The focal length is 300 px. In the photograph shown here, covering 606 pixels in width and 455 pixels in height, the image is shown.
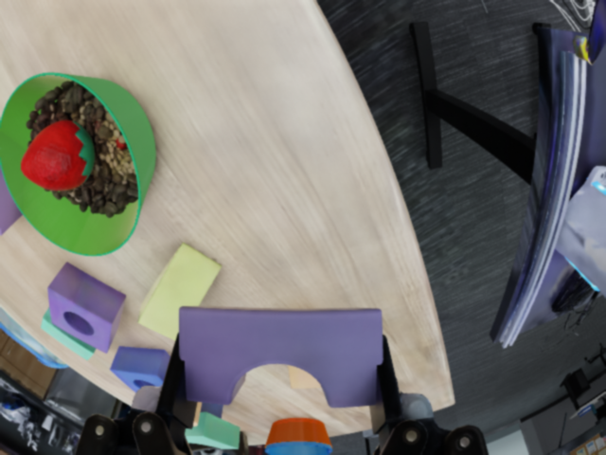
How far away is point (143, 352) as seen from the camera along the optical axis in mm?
306

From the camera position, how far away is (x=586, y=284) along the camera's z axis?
1.267 feet

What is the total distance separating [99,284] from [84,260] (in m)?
0.03

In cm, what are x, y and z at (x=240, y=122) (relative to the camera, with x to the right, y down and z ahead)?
(-3.7, -6.3, 16.7)

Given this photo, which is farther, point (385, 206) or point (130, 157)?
point (385, 206)

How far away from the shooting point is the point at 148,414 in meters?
0.08

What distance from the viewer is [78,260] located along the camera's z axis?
0.23 m

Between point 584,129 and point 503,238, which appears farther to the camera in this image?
point 503,238

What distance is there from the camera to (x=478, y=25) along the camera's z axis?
2.799 ft

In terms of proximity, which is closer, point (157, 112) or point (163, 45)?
point (163, 45)

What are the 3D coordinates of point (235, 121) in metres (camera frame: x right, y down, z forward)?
(-0.040, -0.063, 0.166)

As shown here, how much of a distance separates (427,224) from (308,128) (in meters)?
1.39

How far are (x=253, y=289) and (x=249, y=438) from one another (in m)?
0.51

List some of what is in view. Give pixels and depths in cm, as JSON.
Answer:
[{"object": "yellow triangular block", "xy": [195, 277], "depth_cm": 21.7}, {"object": "green bowl", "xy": [132, 117], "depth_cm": 13.4}, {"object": "purple block", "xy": [243, 336], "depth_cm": 10.0}, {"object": "orange bowl", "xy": [282, 432], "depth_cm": 40.9}, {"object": "red strawberry", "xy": [62, 167], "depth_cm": 12.7}]

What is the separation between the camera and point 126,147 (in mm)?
154

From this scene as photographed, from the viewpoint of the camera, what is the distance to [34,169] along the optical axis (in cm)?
11.9

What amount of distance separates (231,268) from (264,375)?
0.19m

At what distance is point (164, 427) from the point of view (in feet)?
0.24
